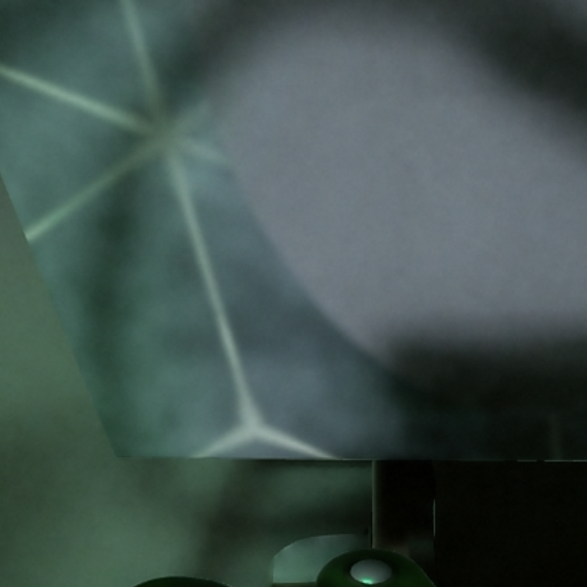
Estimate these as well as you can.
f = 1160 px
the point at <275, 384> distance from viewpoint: 13.7 centimetres.
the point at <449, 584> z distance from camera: 17.4 centimetres.
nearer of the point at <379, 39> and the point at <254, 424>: The point at <379, 39>.
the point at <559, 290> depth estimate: 12.0 centimetres.
